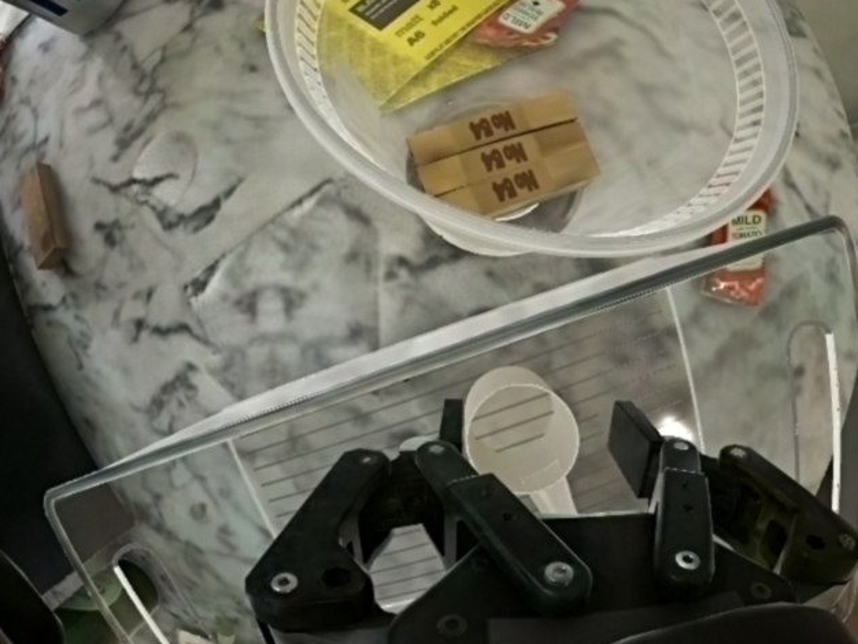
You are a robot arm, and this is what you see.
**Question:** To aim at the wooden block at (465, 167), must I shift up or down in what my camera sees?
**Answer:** Up

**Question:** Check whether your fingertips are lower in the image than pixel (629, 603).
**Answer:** No

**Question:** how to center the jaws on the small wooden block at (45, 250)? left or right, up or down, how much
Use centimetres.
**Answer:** 29.5 cm left; 8.5 cm up

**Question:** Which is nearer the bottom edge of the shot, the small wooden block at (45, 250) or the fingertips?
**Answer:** The fingertips

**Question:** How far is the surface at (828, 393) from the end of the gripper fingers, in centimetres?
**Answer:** Around 21.8 cm

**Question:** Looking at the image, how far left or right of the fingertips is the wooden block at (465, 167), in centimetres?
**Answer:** 2.8 cm left

